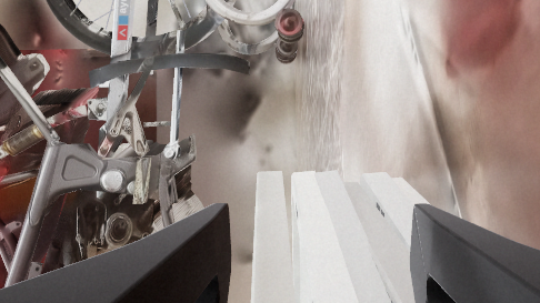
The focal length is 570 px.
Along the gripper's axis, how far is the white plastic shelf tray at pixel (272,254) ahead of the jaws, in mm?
107mm.
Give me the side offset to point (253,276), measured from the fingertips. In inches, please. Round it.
Left by 1in.
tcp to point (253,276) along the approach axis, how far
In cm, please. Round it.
9cm.
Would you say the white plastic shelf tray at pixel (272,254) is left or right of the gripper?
Left.
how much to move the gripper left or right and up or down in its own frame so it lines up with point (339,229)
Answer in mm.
Right by 12mm, then down by 90mm.
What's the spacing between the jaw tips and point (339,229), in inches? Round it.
7in.
